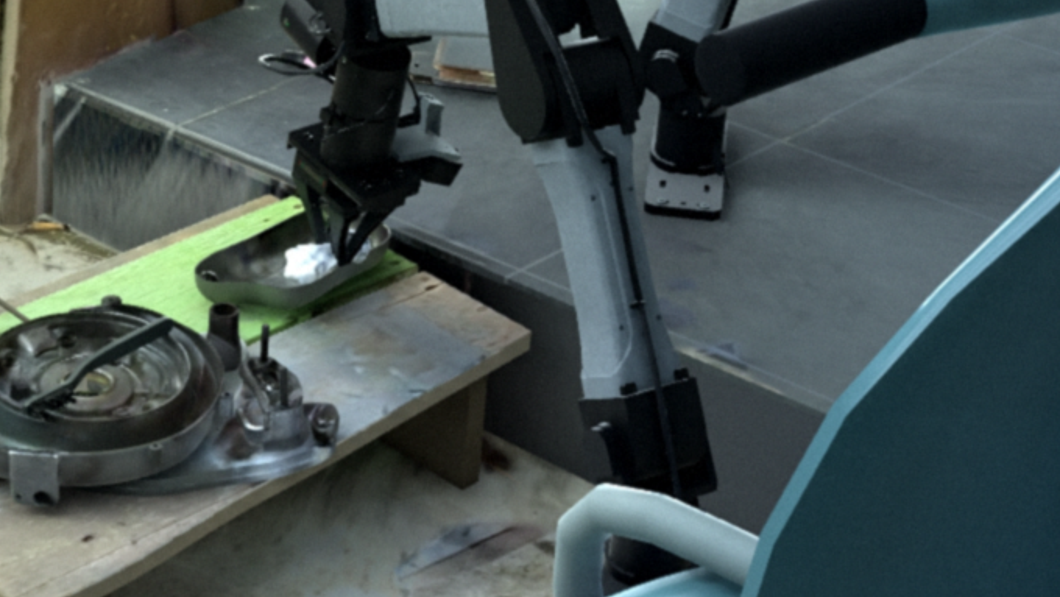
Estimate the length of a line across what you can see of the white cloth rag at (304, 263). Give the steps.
True size ≈ 4.2 cm
Endpoints: (286, 265), (336, 262)
Size in the image = √((336 − 286)² + (265 − 262)²) = 50 px
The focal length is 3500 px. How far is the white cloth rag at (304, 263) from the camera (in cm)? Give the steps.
Distance = focal length × true size ÷ size in the image = 3500 × 4.2 ÷ 50 = 294.0 cm
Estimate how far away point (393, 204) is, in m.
2.84
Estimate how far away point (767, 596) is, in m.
1.76
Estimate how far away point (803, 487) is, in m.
1.71
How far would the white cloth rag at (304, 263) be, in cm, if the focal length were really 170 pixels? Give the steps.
Distance = focal length × true size ÷ size in the image = 170 × 4.2 ÷ 50 = 14.3 cm
